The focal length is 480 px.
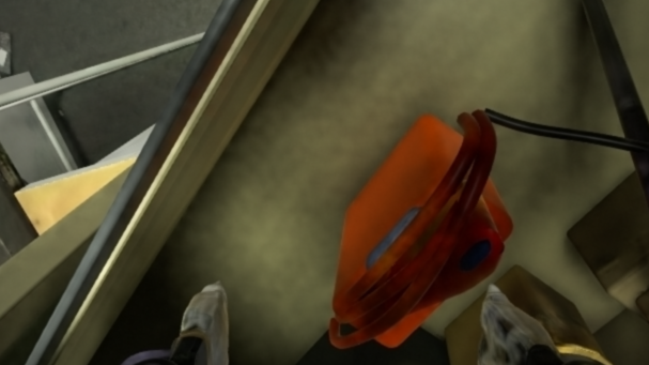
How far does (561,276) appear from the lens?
357 millimetres

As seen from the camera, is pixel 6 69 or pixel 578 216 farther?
pixel 6 69

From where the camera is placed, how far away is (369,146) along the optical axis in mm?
333

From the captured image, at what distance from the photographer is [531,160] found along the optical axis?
0.32 m

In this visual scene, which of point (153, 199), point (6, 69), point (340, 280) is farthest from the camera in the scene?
point (6, 69)

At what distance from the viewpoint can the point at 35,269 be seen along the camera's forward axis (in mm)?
179

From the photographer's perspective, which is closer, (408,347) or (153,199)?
(153,199)

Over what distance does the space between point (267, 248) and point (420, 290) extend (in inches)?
7.93

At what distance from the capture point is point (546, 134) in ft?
0.67

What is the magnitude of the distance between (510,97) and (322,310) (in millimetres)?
219

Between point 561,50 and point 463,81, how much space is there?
0.06 meters

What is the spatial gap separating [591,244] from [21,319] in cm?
31.6

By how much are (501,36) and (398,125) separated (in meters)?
0.08

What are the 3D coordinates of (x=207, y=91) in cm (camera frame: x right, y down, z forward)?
(-3.7, -2.9, 15.1)

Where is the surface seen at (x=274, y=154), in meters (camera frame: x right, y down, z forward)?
(-0.036, -0.020, 0.343)

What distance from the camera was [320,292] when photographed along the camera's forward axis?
387mm

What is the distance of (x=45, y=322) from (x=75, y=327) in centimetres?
13.0

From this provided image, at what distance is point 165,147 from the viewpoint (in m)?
0.08

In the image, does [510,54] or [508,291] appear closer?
[510,54]

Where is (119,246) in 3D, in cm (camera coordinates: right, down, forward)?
(-7.8, 2.4, 18.0)

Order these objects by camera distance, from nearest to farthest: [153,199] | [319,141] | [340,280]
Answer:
[153,199] < [340,280] < [319,141]

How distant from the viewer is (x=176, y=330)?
42.1 cm

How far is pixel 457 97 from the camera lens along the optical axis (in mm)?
313
